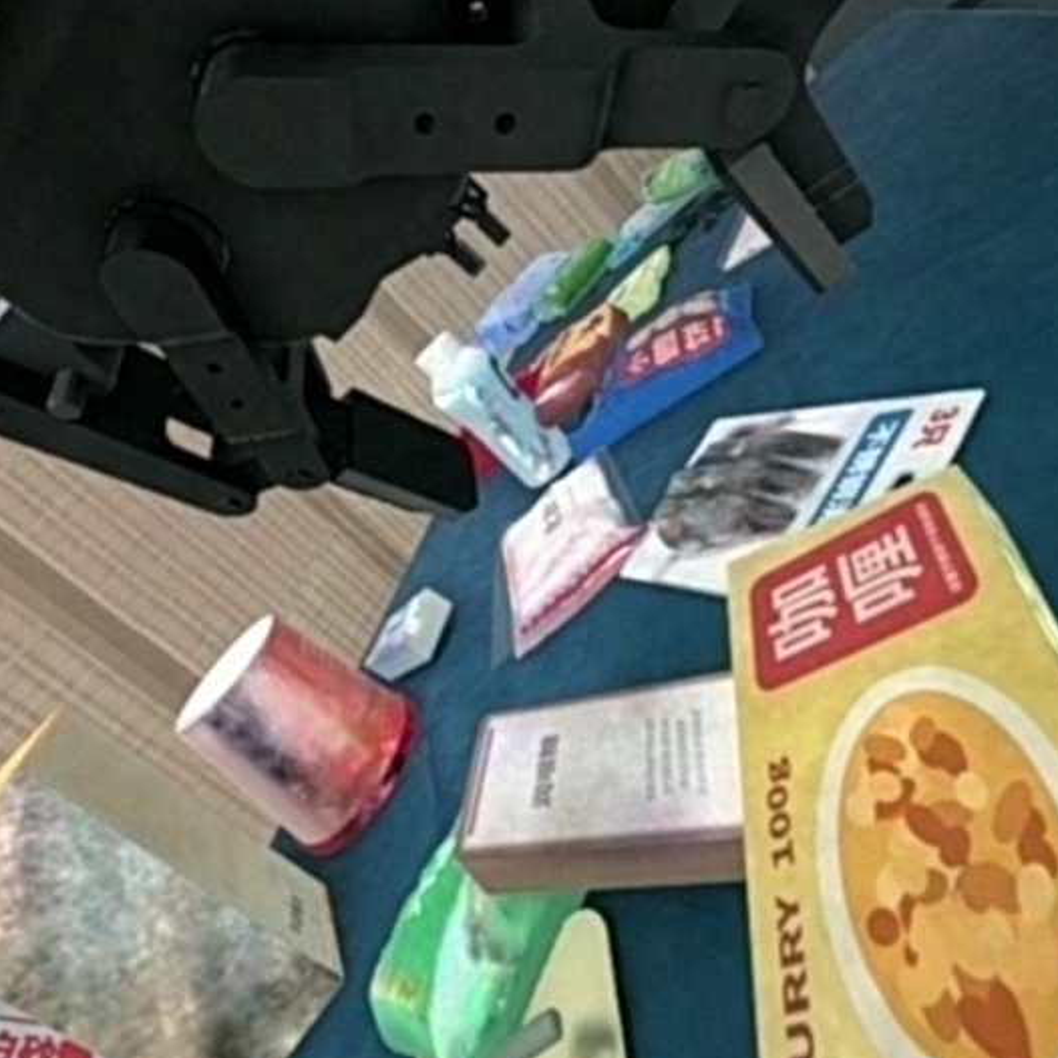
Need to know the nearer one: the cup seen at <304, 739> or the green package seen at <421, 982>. the green package
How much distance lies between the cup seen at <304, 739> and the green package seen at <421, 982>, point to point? approx. 18.1 centimeters
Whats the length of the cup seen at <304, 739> approx. 13.5 centimeters
